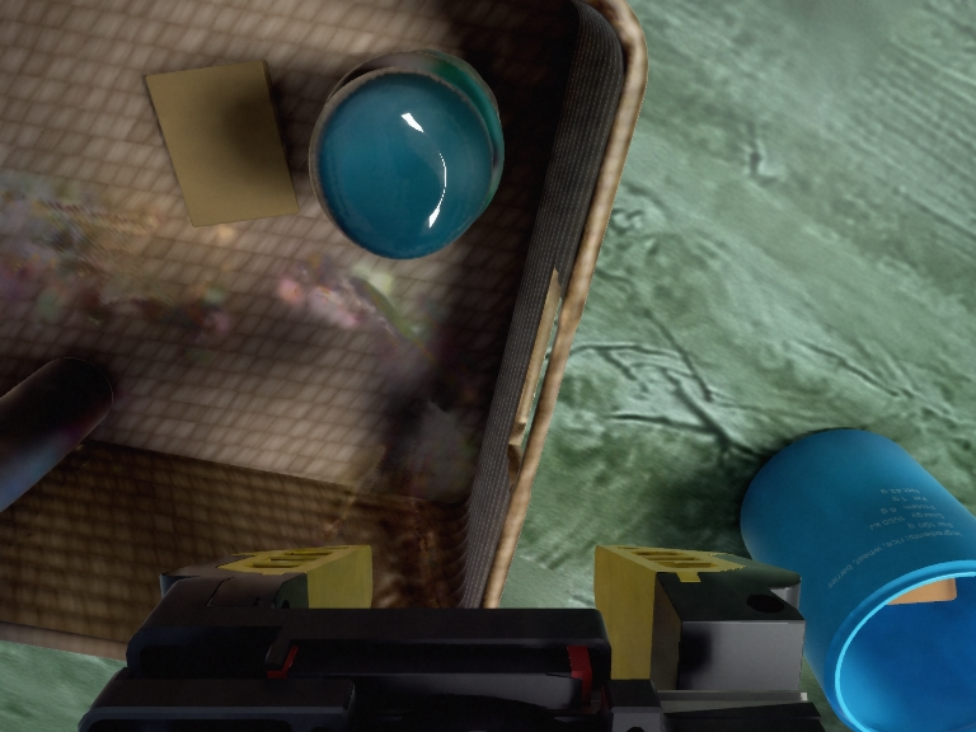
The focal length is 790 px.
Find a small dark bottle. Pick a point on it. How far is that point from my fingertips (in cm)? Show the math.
Where the fingertips would meet: pixel (483, 568), depth ≈ 20.3 cm
Small dark bottle: pixel (75, 390), depth ≈ 35.1 cm
Ahead = object depth - fingertip depth = 35.1 - 20.3 = 14.8 cm
Right of the fingertips ≈ -18.2 cm
Down from the fingertips ≈ -4.1 cm
Straight-line distance = √(ahead² + right² + down²) = √(14.8² + (-18.2)² + (-4.1)²) = 23.8 cm
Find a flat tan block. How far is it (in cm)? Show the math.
Location: (217, 144)
Edges: (205, 67), (239, 220)
Apparent size = √((239 - 205)² + (220 - 67)²) = 157 px
True size ≈ 6.4 cm
Depth = focal length · true size / apparent size = 790 · 6.4 / 157 = 32.2 cm
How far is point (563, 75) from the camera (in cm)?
32.9
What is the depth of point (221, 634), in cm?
11.5
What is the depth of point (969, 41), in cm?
33.4
